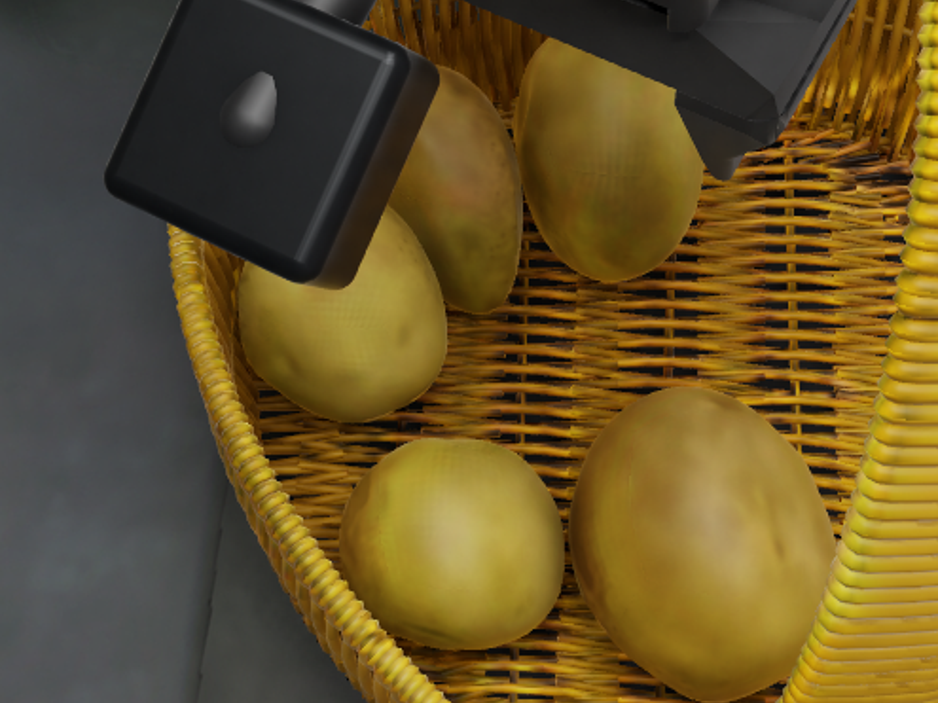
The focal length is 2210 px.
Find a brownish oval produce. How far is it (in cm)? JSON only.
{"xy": [717, 571], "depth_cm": 48.7}
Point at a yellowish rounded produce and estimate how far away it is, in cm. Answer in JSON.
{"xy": [465, 584], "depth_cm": 49.2}
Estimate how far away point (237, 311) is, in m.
0.551
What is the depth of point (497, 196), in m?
0.544
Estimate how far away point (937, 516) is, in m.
0.313
